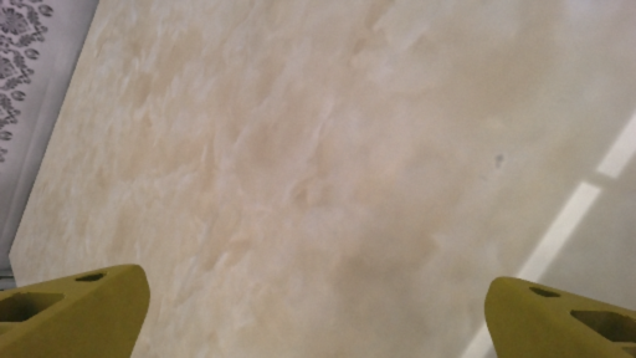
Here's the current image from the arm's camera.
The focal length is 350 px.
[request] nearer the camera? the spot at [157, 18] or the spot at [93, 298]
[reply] the spot at [93, 298]
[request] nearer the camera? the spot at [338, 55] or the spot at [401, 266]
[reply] the spot at [401, 266]
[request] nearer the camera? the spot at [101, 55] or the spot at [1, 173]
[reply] the spot at [101, 55]
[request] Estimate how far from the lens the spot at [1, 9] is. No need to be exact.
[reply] approximately 42 centimeters
